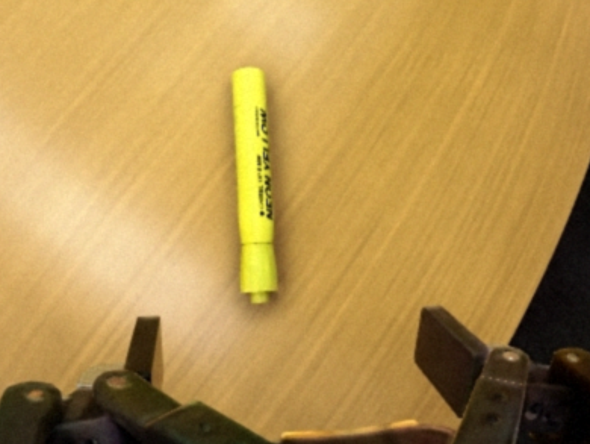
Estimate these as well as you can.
the yellow marker at (x=257, y=212) vertical misalignment, end effector frame: 2.2 centimetres up
the spot at (x=270, y=400) vertical misalignment, end effector frame: 7.2 centimetres down
